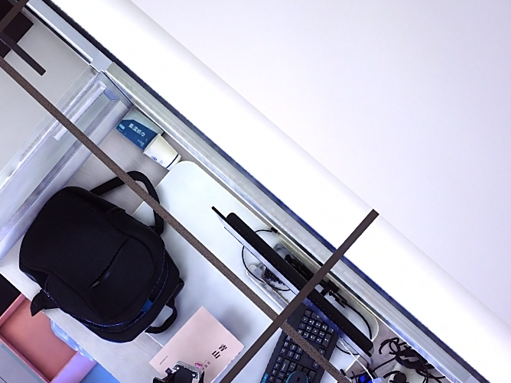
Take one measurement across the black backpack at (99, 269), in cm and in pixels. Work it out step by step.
True span ≈ 46.4 cm
Edge pixels: (78, 186), (119, 343)
Span in pixels = √((119 − 78)² + (343 − 186)²) = 162 px
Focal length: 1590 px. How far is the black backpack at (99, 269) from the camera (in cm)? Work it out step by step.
Depth = focal length × true span ÷ span in pixels = 1590 × 46.4 ÷ 162 = 455.4 cm
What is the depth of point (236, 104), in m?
2.488
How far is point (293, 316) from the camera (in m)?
4.315
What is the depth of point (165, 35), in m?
2.395
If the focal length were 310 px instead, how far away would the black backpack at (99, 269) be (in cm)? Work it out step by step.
Depth = focal length × true span ÷ span in pixels = 310 × 46.4 ÷ 162 = 88.8 cm
